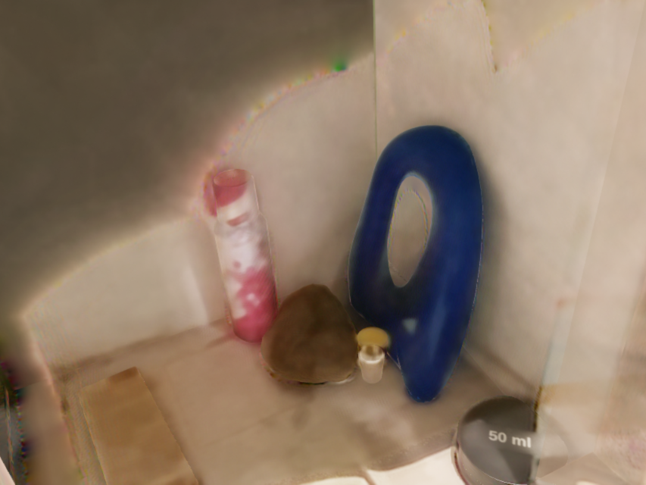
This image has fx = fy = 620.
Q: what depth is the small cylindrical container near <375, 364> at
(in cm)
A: 48.7
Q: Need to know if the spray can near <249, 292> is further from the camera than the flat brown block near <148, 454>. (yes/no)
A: Yes.
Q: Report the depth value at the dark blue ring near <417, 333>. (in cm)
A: 48.5
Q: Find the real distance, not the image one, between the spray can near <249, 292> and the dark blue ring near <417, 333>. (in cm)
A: 14.2
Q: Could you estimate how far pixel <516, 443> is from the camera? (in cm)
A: 41.7
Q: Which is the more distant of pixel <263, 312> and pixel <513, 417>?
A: pixel <263, 312>
